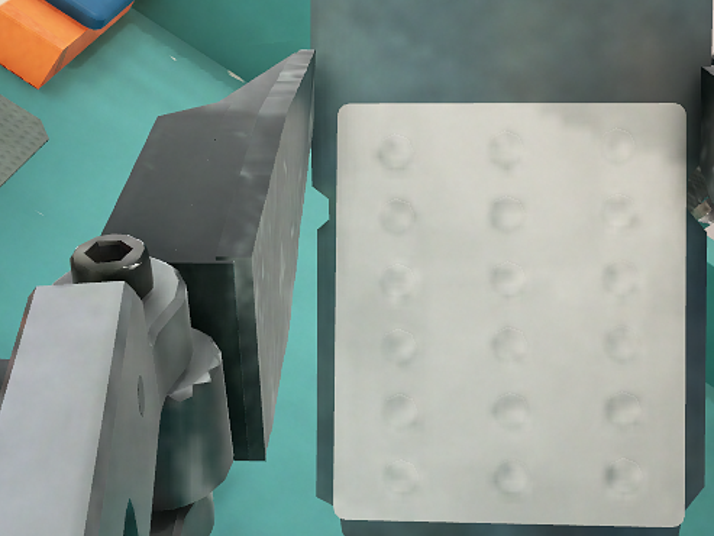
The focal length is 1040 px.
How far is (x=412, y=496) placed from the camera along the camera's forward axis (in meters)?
0.127

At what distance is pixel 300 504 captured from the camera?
1.184 ft

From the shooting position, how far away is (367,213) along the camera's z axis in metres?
0.128

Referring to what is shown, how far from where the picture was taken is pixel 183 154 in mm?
93

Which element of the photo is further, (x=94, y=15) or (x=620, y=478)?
(x=94, y=15)

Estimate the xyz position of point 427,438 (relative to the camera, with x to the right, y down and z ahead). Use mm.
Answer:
(9, 21, 127)

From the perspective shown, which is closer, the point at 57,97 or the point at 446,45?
the point at 446,45

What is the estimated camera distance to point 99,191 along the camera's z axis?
42.6cm

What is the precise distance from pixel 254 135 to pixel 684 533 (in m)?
0.446

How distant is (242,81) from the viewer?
56.8 centimetres

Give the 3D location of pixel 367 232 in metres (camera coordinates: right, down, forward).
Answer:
(0.001, -0.004, 0.128)

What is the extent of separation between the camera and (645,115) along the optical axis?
0.126 metres

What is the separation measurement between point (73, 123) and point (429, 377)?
357 millimetres

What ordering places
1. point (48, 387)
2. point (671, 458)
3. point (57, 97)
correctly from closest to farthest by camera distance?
point (48, 387)
point (671, 458)
point (57, 97)

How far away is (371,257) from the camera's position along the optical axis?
0.128 m

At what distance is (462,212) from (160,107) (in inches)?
15.52

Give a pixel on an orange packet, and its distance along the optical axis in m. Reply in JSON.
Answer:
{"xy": [2, 0], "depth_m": 0.454}

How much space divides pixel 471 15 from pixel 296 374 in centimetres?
29.5
